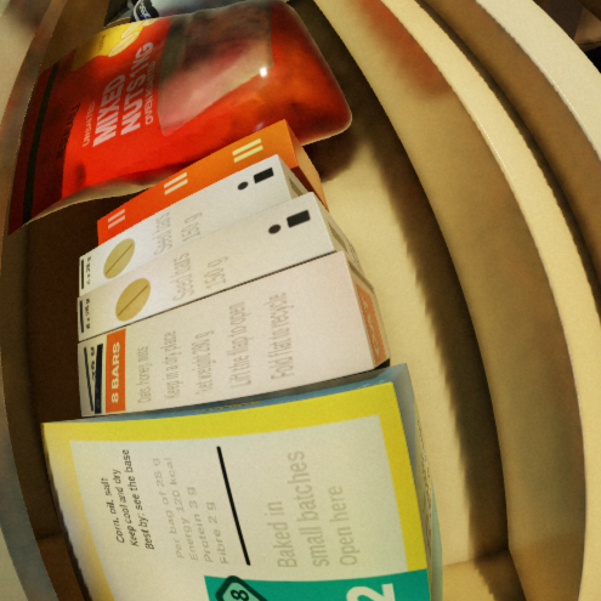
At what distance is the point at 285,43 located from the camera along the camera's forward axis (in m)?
0.181

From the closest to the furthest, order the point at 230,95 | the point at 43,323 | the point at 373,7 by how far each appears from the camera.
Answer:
the point at 373,7 → the point at 230,95 → the point at 43,323

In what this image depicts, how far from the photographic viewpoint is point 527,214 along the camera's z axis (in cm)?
7.5

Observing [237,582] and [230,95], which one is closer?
[237,582]

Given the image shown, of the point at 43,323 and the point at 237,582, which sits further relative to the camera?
the point at 43,323

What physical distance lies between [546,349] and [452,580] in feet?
0.593

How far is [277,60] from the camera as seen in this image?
0.584 feet

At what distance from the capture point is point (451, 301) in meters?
0.202

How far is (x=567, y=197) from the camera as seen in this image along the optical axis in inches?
2.80

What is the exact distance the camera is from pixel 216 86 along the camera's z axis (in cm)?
18.3

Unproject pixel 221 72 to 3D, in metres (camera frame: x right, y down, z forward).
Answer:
(-0.047, -0.146, 0.183)

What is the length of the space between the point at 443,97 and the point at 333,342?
9.7 centimetres

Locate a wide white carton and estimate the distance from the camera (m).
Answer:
(289, 318), 0.135 m

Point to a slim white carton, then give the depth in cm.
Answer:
[273,230], 14.2 cm

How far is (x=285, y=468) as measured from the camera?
3.81 inches

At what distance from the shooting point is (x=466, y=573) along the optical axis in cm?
15.7

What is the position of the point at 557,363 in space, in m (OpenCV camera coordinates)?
(0.071, 0.018, 0.076)

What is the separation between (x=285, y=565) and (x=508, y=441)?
0.436 feet

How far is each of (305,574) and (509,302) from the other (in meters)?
0.117
